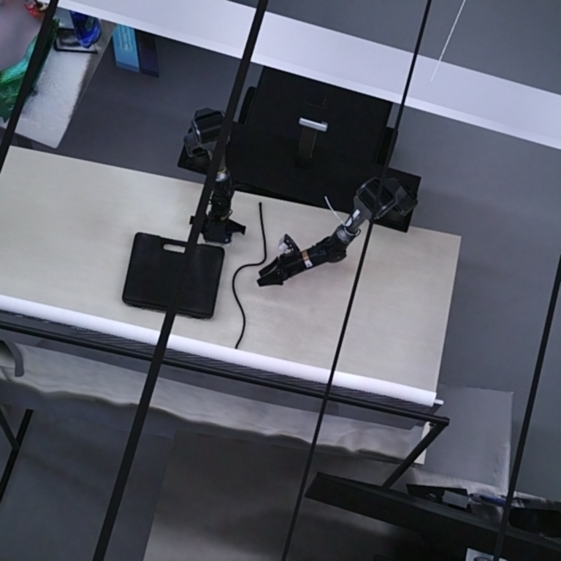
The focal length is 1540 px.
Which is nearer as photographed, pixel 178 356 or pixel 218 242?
pixel 178 356

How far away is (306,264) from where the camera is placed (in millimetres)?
4384

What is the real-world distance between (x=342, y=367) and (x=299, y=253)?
1.246 ft

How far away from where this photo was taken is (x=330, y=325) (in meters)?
4.547

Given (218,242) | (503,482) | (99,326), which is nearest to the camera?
(99,326)

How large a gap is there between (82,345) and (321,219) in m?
1.327

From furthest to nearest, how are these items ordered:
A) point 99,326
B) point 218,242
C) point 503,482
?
point 503,482 > point 218,242 > point 99,326

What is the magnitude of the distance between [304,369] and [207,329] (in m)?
1.059

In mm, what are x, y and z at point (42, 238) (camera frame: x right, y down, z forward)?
(-706, -124, 4557)

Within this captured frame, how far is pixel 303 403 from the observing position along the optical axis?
146.36 inches

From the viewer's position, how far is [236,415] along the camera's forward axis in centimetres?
425.3

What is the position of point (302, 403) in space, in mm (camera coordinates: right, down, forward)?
(54, 297, 3719)

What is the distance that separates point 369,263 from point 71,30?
4.012 feet

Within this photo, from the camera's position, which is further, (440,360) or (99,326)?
(440,360)

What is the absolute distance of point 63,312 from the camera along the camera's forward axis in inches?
137.45

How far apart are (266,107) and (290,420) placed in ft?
4.178

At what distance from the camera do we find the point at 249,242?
4.599m

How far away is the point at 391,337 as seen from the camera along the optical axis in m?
4.551

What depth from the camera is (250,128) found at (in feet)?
15.364

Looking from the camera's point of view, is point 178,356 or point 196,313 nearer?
point 178,356

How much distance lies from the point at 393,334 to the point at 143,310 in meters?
0.740

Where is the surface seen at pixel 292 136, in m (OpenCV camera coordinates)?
(0.039, -0.463, 4.936)

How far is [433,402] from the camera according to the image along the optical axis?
3501mm
